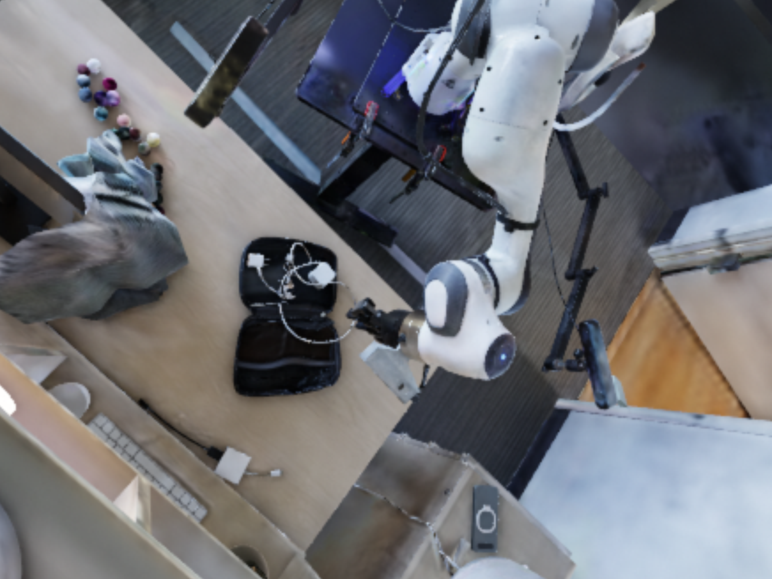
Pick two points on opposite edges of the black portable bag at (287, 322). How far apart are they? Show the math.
True size ≈ 33.6 cm
Opposite edges: (287, 237), (287, 394)
Size in the image = 394 − 237 = 157 px
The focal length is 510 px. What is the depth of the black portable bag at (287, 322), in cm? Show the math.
Depth = focal length × true size ÷ size in the image = 510 × 33.6 ÷ 157 = 109.1 cm
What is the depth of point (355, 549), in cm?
132.6
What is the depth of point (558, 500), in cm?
180.2
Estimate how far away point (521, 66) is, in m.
0.626
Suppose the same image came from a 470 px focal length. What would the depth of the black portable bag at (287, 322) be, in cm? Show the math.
Depth = focal length × true size ÷ size in the image = 470 × 33.6 ÷ 157 = 100.6 cm
